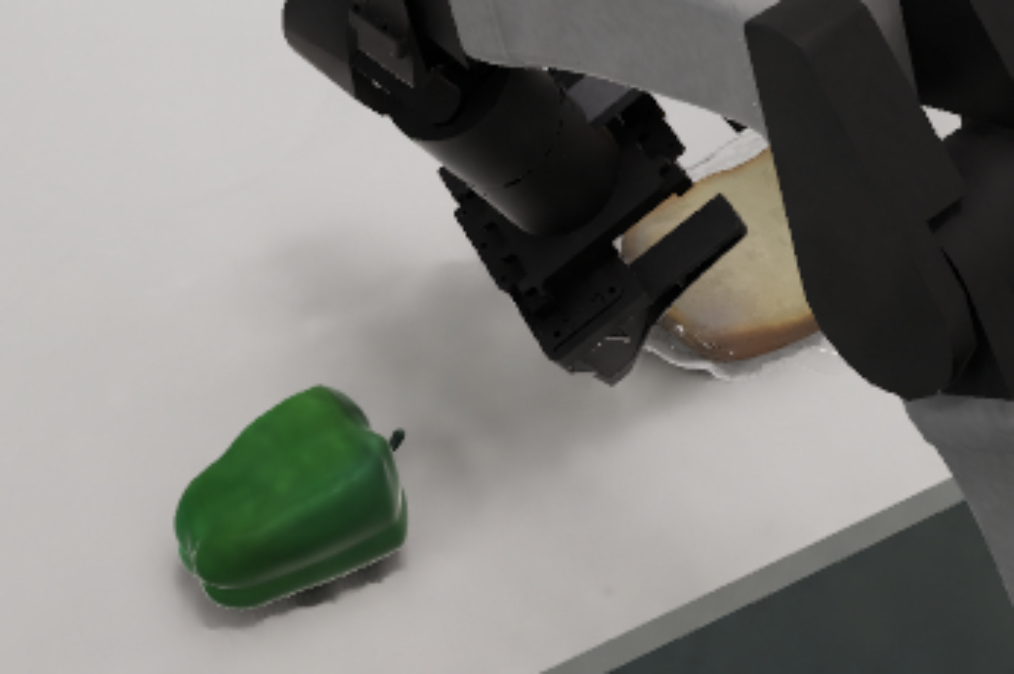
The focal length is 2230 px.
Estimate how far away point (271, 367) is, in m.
1.039
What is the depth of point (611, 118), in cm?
93.7
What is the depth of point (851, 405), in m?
1.036
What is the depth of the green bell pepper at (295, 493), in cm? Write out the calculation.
Real size ≈ 9.4 cm
Opposite edges: (178, 540), (392, 455)
Apparent size = √((392 − 178)² + (540 − 455)²) = 230 px
Depth = focal length × real size / apparent size = 2230 × 9.4 / 230 = 91.1 cm
